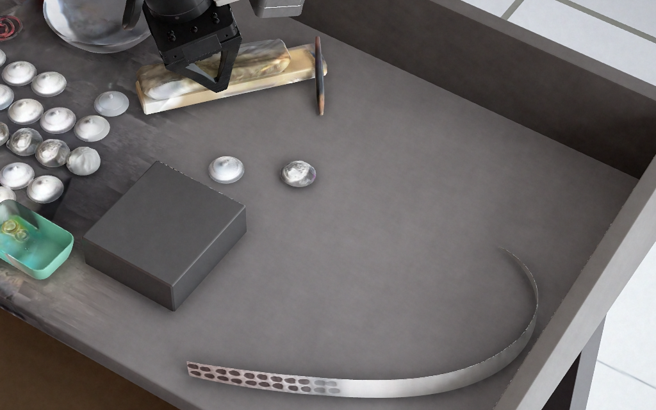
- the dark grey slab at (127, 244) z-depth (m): 1.35
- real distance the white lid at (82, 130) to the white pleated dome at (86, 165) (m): 0.05
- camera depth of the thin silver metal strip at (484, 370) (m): 1.30
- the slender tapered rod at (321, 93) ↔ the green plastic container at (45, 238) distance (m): 0.27
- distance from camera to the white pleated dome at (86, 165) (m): 1.43
